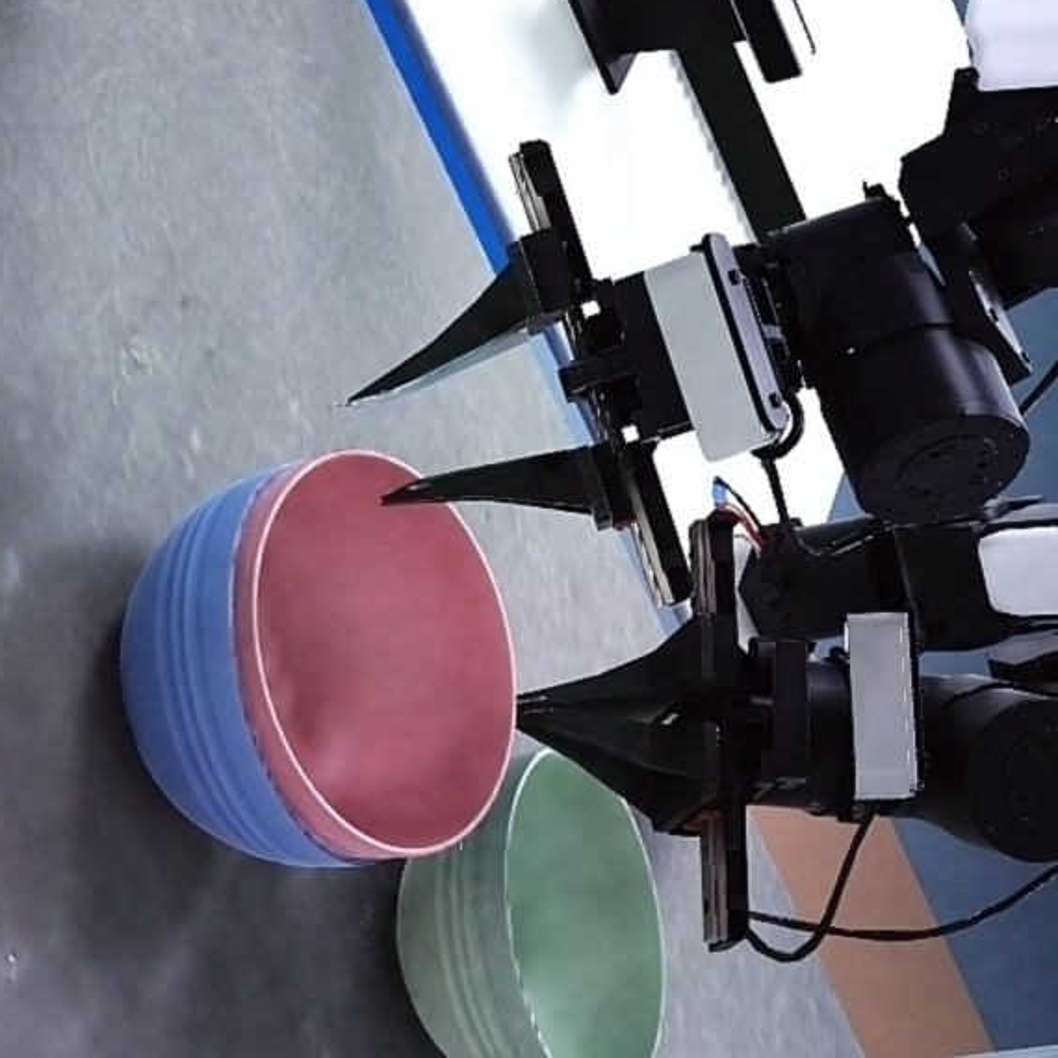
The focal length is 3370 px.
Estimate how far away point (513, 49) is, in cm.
163.5
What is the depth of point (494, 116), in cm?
160.3
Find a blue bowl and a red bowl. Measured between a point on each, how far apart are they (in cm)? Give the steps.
Blue bowl: at (169, 622), depth ≈ 115.7 cm
Red bowl: at (327, 696), depth ≈ 125.9 cm
Offset across the image ≈ 6.0 cm
Depth offset = 125.9 - 115.7 = 10.2 cm
Distance = sqrt(offset across the image^2 + depth offset^2) = sqrt(6.0^2 + 10.2^2) = 11.8 cm
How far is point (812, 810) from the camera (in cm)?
130.4
